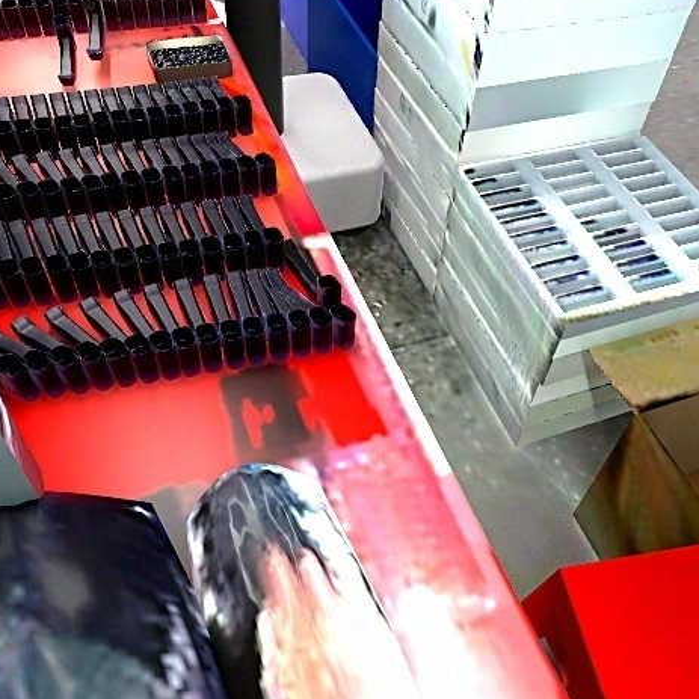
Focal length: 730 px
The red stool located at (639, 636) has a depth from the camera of three feet.
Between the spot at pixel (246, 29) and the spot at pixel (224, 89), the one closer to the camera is the spot at pixel (224, 89).
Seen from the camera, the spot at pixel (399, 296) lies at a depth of seven feet.
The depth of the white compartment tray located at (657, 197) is five feet.
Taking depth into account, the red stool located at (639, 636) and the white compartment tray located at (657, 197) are four feet apart.
